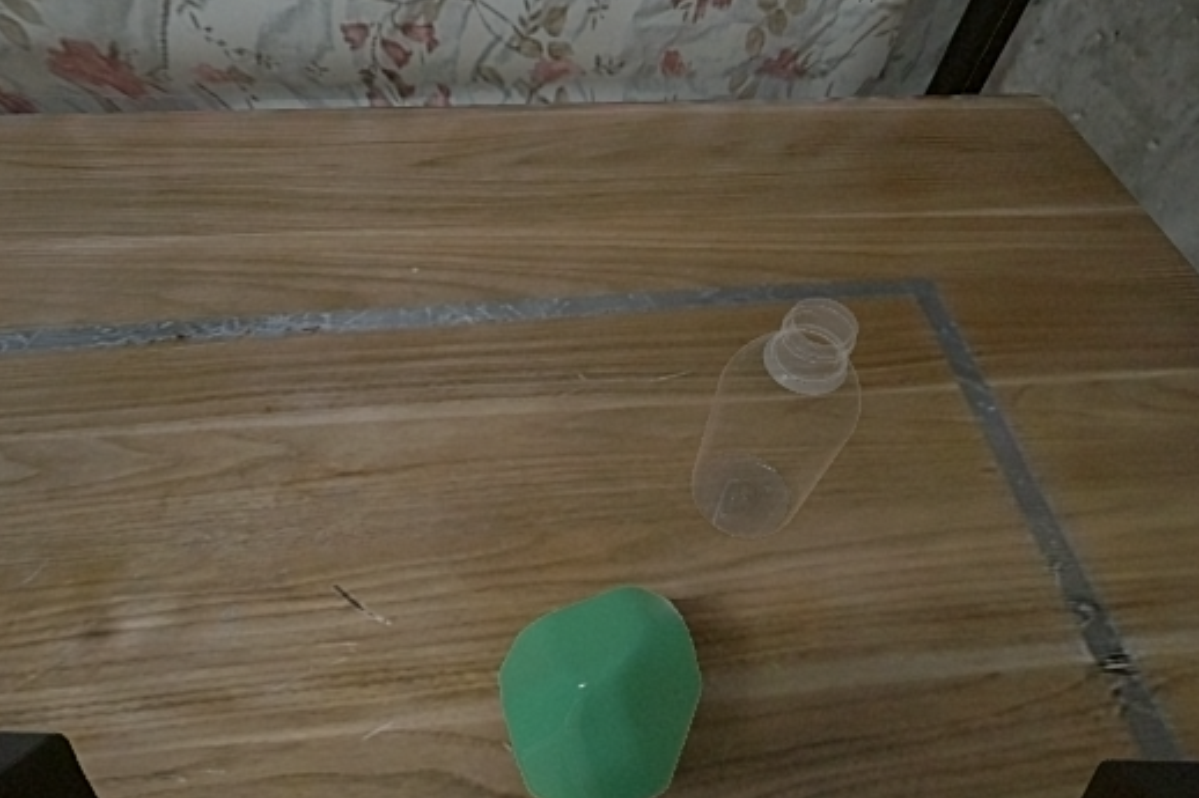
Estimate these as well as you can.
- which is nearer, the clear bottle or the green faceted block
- That would be the green faceted block.
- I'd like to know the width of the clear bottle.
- Somewhere near 5.7 cm.
